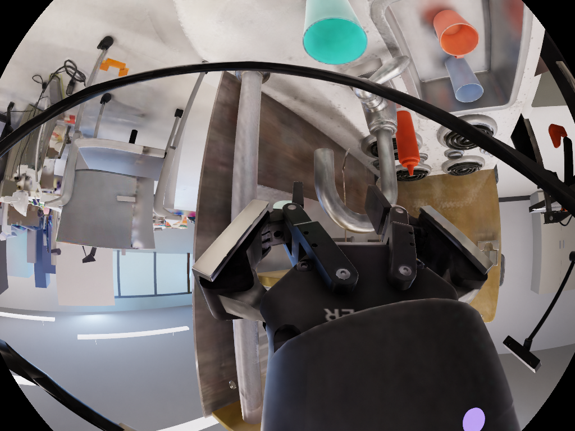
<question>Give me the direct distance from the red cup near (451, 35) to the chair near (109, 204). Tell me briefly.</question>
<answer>Close to 34.5 in.</answer>
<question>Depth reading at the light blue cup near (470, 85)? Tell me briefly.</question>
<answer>It's about 8.3 in away.</answer>
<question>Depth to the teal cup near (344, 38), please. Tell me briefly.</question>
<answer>I'd estimate 5.5 in.</answer>
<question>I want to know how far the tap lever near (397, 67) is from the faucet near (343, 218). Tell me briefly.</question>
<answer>I get 6.5 in.</answer>
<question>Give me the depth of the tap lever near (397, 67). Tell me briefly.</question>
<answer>Roughly 6.6 in.</answer>
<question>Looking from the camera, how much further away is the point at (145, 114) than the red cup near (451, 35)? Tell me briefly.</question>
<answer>Roughly 37.0 in farther from the camera.</answer>
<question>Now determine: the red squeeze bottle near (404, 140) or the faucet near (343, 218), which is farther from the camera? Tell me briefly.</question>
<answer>The red squeeze bottle is the farther one.</answer>
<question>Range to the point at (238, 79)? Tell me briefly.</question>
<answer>It's 9.4 in away.</answer>
